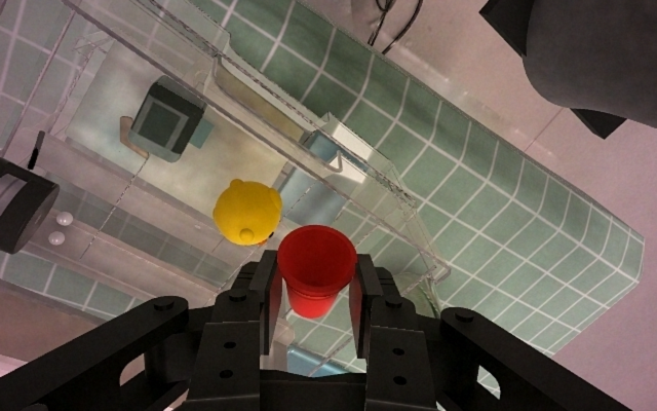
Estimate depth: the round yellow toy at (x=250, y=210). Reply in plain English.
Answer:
In this image, the depth of the round yellow toy at (x=250, y=210) is roughly 19.4 cm.
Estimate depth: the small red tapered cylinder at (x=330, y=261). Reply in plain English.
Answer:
In this image, the depth of the small red tapered cylinder at (x=330, y=261) is roughly 16.0 cm.
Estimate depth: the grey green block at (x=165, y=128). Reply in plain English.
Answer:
In this image, the depth of the grey green block at (x=165, y=128) is roughly 17.4 cm.
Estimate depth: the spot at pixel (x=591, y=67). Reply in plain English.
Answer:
In this image, the depth of the spot at pixel (x=591, y=67) is roughly 26.3 cm.
